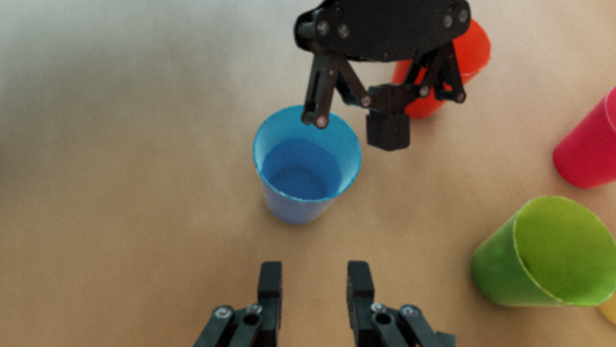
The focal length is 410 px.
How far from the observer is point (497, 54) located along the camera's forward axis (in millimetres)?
455

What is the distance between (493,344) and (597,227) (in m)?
0.12

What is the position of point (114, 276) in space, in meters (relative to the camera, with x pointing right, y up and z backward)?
(-0.145, -0.077, -0.306)

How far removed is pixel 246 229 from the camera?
0.33m

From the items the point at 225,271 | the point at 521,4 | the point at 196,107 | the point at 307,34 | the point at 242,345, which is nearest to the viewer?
the point at 242,345

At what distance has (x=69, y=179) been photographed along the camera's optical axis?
1.092ft

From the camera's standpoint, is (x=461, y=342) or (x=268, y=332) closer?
(x=268, y=332)

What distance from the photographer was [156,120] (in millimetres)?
366

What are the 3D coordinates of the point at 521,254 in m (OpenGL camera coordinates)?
(0.183, -0.069, -0.352)

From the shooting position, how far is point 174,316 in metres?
0.30

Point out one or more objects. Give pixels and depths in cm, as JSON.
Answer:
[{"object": "green plastic cup", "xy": [517, 271], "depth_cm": 27.2}, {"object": "blue plastic cup", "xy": [329, 158], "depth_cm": 32.2}]

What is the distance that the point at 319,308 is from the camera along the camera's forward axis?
316mm

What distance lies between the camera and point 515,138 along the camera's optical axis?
0.41 m

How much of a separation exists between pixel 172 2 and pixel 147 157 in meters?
0.18

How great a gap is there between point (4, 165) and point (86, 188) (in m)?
0.07

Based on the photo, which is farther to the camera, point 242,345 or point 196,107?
point 196,107

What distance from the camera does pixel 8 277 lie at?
0.30m

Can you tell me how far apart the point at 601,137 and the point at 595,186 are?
67mm
